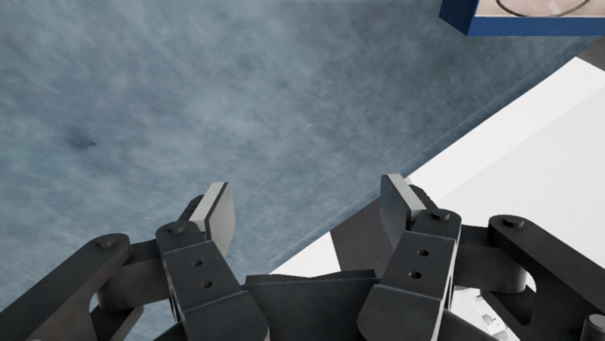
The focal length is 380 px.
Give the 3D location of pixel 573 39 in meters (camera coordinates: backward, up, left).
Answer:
(-0.309, 0.107, -0.223)

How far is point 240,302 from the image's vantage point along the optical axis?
2.65 inches

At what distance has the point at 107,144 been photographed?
301 millimetres

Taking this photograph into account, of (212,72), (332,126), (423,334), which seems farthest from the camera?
(332,126)

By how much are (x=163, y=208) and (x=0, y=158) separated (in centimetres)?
12.9

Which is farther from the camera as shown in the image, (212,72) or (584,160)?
(584,160)

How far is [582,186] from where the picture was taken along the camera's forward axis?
1.604m

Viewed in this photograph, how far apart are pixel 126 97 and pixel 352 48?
6.83 inches

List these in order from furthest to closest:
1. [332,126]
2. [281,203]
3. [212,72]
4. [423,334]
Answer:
1. [281,203]
2. [332,126]
3. [212,72]
4. [423,334]

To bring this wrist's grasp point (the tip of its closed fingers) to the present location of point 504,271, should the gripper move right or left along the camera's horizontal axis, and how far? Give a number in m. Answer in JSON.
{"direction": "right", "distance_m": 0.054}

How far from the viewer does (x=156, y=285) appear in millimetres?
109

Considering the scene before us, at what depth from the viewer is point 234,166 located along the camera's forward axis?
1.093 feet

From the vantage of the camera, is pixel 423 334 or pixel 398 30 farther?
pixel 398 30

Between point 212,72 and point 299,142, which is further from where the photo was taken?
point 299,142

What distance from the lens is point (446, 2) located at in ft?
0.729

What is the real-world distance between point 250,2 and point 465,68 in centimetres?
18.1

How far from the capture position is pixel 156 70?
0.891 feet

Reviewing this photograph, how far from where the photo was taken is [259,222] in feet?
1.248

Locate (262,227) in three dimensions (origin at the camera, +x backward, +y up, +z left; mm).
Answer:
(-385, -58, 41)

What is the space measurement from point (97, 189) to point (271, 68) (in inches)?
7.31

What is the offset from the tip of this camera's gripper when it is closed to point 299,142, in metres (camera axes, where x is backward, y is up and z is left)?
(-0.173, 0.037, 0.004)

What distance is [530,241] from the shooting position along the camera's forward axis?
9.6 centimetres

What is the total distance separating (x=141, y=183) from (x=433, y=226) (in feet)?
0.938

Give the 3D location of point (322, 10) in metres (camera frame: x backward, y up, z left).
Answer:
(-0.264, 0.112, -0.014)

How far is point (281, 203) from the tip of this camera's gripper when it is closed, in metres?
0.215

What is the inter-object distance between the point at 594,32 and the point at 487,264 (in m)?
0.189

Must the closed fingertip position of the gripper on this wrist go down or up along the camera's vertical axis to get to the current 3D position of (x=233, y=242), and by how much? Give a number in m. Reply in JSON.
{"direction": "down", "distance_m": 0.062}
